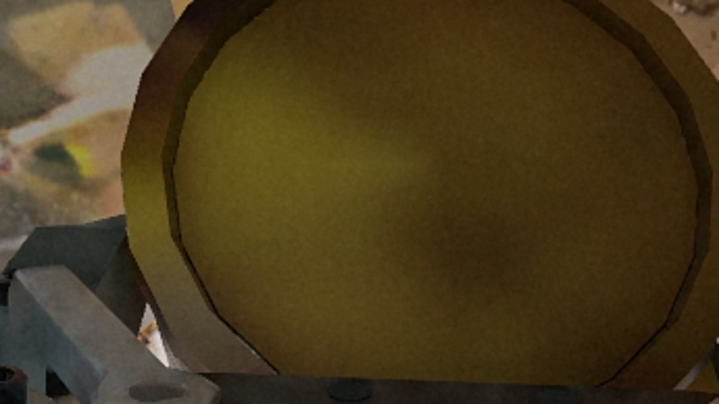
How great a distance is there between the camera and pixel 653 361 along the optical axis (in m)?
0.182

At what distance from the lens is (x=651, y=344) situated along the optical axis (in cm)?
18.4

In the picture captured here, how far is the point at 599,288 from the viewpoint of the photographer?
0.619 feet

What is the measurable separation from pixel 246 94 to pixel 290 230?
22 mm

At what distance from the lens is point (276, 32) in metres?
0.204

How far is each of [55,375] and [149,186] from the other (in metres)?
0.050

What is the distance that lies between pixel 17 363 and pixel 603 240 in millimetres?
79

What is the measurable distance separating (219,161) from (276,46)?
20 millimetres

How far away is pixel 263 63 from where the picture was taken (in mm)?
202

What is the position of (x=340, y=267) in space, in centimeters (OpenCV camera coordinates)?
(-0.2, 0.9, 19.0)

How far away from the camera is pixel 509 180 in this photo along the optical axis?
0.196 metres

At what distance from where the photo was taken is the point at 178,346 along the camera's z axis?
18.4cm

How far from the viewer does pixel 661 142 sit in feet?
0.649

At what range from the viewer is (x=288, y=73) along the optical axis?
0.663 ft

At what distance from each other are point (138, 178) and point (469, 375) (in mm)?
51

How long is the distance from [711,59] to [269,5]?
0.325m

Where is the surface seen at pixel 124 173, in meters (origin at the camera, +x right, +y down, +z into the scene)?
(-0.031, -0.004, 0.192)

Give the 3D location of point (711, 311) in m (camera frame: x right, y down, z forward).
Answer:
(0.045, 0.014, 0.184)
